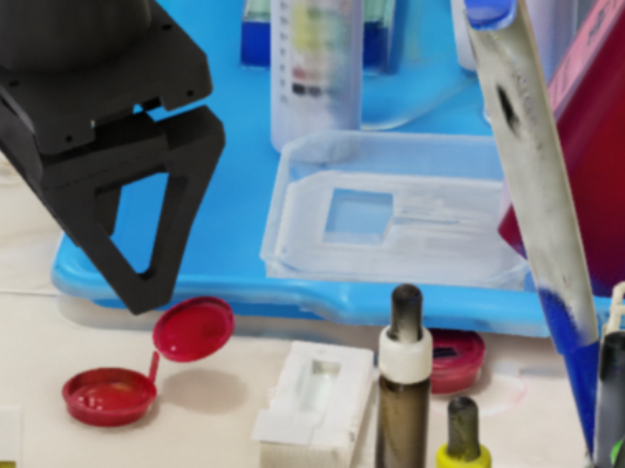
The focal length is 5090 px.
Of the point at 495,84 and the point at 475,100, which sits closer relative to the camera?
the point at 495,84

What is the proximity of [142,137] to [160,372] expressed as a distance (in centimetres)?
29.1

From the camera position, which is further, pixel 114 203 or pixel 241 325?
pixel 241 325

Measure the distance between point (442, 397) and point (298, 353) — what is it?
59 mm

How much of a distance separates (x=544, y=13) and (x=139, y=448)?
12.22 inches

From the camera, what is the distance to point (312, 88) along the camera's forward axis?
83.96 inches

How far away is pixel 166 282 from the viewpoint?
1.776m

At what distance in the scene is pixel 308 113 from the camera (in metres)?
2.139

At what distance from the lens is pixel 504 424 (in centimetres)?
197.5

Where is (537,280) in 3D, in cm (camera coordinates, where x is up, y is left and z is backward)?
(-1.6, -7.9, -178.9)

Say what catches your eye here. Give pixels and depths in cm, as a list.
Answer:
- micropipette [563,277]: 178.6 cm

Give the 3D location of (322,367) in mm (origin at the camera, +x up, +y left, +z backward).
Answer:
(-52, -4, -1988)

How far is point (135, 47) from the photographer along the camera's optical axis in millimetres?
1734

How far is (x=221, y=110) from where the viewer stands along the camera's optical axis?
219.3cm

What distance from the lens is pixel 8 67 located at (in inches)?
68.30

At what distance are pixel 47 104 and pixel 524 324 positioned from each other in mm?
342

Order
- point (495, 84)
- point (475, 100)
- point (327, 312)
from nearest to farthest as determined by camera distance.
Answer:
point (495, 84), point (327, 312), point (475, 100)

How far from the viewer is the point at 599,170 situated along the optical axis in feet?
6.574
